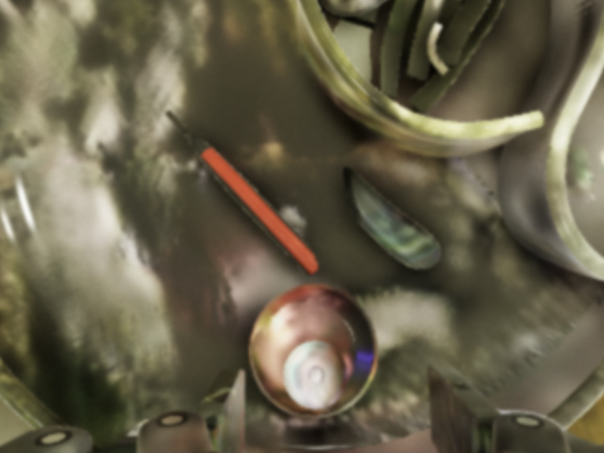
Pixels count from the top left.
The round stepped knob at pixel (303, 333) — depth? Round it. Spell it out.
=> sixteen centimetres
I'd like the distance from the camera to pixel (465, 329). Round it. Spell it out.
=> eighteen centimetres
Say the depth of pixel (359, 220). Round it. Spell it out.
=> eighteen centimetres
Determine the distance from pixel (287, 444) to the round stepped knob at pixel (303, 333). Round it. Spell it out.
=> four centimetres
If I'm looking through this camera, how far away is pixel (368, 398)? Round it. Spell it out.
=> seventeen centimetres
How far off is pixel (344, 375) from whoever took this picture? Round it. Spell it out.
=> fifteen centimetres
